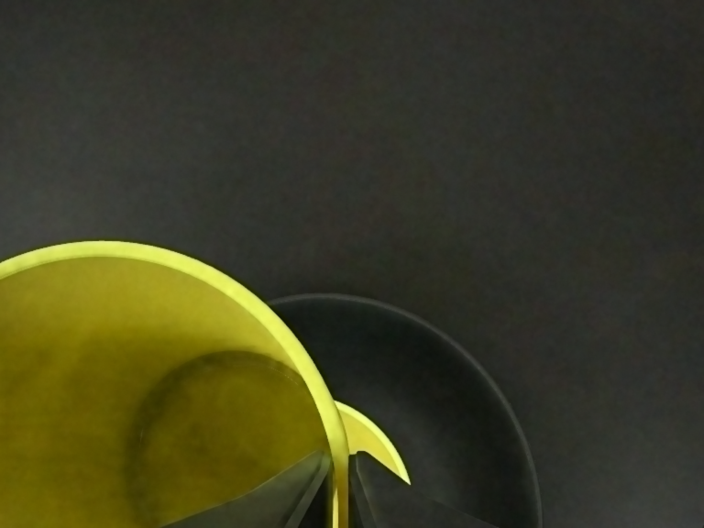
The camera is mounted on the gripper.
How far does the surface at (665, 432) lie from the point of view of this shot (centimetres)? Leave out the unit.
33.8
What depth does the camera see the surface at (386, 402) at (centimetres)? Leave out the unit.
35.0
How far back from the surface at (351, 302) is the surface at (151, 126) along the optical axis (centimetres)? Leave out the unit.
10.9
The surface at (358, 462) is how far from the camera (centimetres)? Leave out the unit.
9.1
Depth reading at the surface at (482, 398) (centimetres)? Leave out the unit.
30.7
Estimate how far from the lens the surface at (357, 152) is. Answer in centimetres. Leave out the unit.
39.6
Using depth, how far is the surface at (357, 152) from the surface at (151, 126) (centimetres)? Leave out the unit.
12.0
